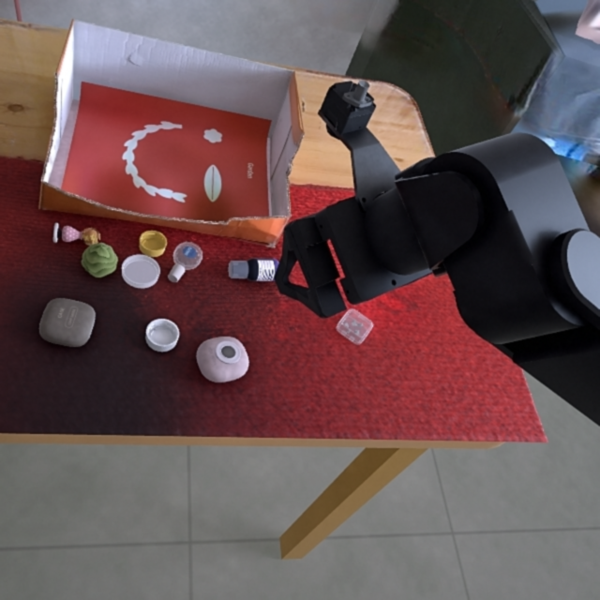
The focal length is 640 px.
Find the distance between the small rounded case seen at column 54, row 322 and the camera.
~25.3 in

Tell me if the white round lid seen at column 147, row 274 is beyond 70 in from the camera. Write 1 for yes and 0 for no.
0

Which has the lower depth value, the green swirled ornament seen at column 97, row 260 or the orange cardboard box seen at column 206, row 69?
The green swirled ornament

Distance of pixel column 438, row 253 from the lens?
~14.0 in

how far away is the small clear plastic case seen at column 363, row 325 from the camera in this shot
~30.4 in

